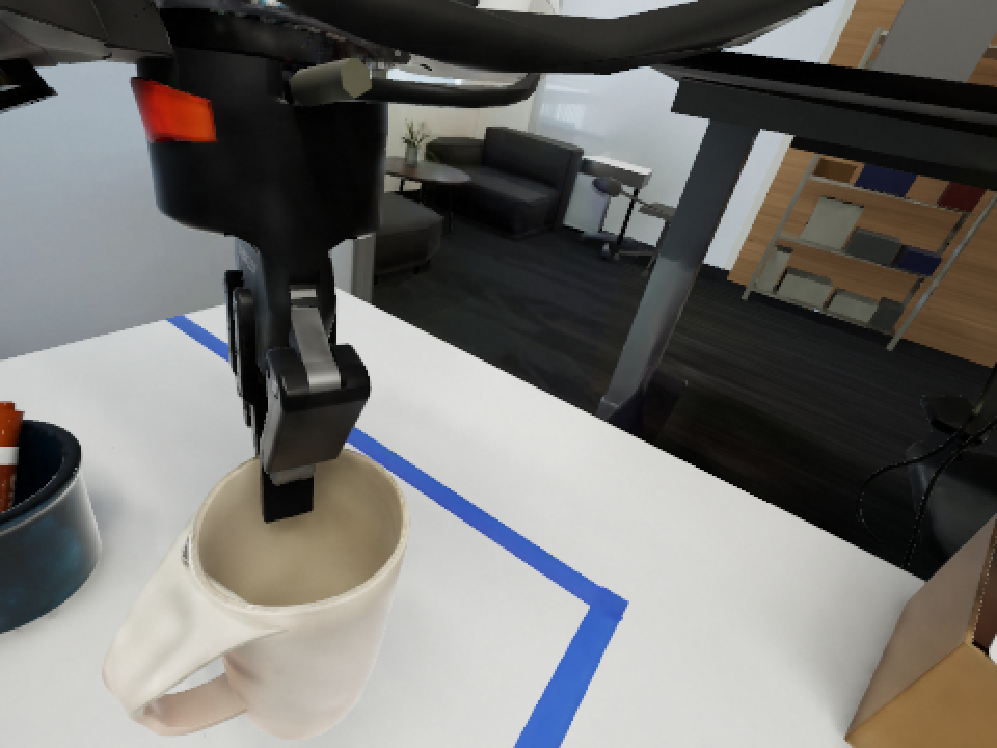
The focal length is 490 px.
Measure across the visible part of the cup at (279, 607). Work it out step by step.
True size ≈ 9.6 cm
Endpoints: (174, 540), (373, 666)
Size in the image = √((373 - 174)² + (666 - 540)²) = 236 px
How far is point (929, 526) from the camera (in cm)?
95.1
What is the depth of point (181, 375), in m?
0.545
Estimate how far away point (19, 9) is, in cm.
8.8
